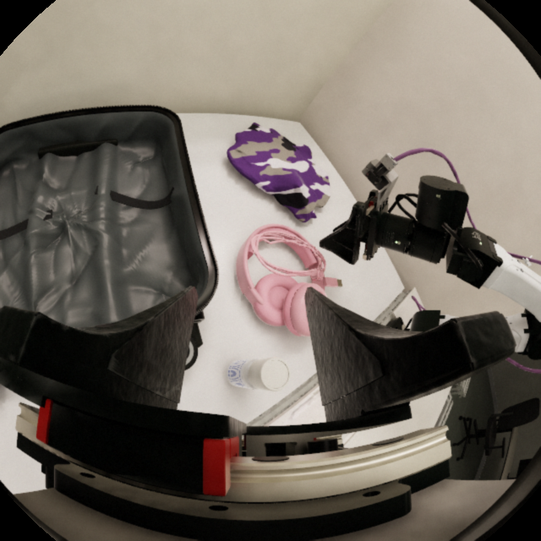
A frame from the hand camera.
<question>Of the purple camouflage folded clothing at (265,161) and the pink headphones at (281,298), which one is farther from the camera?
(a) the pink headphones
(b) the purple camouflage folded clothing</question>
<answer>b</answer>
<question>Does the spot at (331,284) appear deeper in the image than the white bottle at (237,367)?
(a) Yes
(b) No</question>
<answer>a</answer>
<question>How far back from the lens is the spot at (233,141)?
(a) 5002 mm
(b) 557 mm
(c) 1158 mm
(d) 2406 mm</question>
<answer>b</answer>
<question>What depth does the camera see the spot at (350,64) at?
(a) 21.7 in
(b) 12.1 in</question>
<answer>a</answer>
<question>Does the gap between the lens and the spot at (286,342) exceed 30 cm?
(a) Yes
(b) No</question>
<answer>a</answer>
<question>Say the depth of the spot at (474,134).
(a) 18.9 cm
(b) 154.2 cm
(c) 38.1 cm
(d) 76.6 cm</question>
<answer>c</answer>
